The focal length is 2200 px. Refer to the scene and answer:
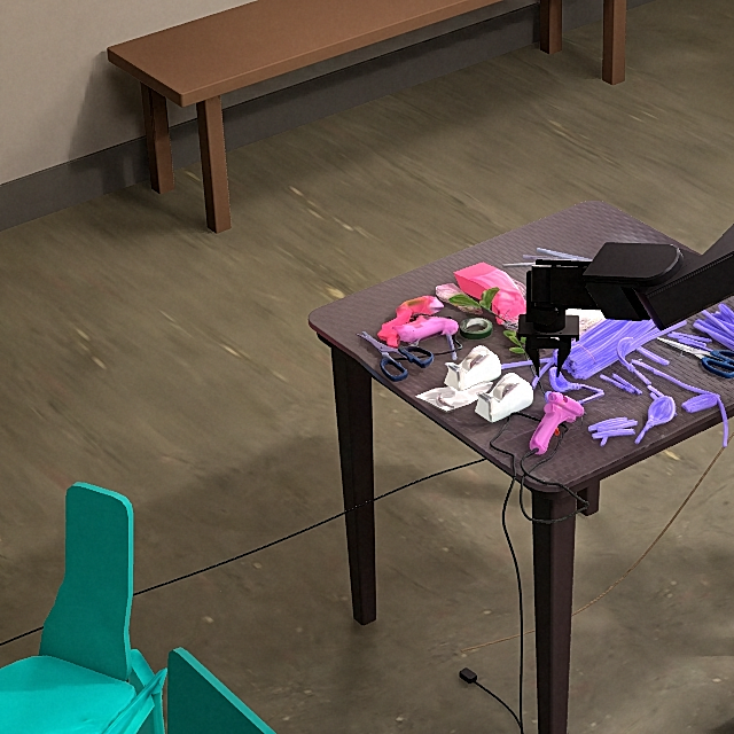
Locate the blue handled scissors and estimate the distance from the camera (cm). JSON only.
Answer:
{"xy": [727, 364], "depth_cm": 386.3}

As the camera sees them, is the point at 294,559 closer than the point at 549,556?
No

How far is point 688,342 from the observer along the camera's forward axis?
3.938 m

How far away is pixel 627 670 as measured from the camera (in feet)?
14.055

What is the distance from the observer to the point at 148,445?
5.009 m

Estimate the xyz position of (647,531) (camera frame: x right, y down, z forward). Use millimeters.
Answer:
(595, 349, 4659)

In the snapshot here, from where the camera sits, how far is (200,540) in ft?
15.407

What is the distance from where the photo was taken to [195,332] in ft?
17.786

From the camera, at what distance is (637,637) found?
171.96 inches

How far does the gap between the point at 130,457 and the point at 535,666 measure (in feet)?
3.805

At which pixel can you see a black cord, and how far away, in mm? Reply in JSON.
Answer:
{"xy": [463, 673], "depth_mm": 4273}

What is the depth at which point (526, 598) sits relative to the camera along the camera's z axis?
448.6 cm

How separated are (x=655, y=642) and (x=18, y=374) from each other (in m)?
1.774

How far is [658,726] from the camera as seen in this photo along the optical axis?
4.144m

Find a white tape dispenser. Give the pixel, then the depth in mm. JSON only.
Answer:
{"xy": [523, 392], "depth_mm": 3780}

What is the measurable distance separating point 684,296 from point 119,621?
1064 mm

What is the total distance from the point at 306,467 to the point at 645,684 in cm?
102.1

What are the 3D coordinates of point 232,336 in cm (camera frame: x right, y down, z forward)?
(-33.1, -7.5, 539.6)

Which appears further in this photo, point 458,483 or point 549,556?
point 458,483
